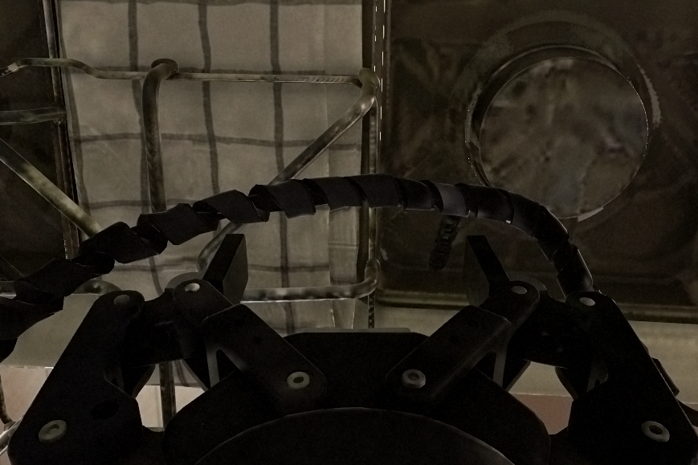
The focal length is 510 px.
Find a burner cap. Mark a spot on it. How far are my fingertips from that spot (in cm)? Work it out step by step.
Where the fingertips would meet: pixel (356, 241), depth ≈ 21.4 cm
Burner cap: pixel (584, 108), depth ≈ 26.5 cm
Ahead = object depth − fingertip depth = 26.5 − 21.4 = 5.1 cm
Right of the fingertips ≈ 11.8 cm
Down from the fingertips ≈ -6.3 cm
Distance = √(ahead² + right² + down²) = √(5.1² + 11.8² + (-6.3)²) = 14.3 cm
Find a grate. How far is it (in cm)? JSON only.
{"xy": [64, 205], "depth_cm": 23.9}
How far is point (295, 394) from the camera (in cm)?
10.9
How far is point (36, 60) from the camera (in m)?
0.253
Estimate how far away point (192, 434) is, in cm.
10.7
